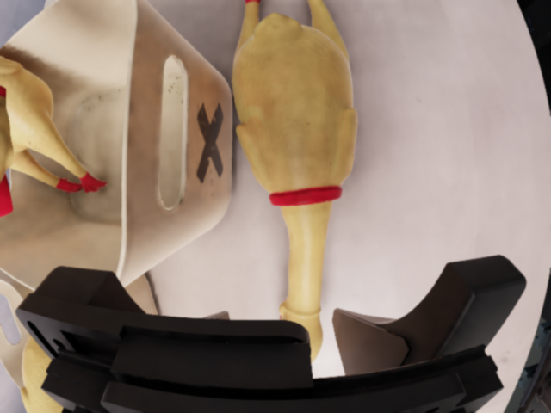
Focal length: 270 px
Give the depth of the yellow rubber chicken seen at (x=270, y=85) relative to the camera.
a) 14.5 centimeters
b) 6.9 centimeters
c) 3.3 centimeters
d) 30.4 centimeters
a)
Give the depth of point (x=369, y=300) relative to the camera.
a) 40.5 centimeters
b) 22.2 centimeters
b)
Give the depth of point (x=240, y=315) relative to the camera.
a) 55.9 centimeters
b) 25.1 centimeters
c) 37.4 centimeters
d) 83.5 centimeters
b)
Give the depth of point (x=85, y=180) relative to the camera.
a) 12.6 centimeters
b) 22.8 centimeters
b)
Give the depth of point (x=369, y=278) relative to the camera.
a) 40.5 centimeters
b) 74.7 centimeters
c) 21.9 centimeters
c)
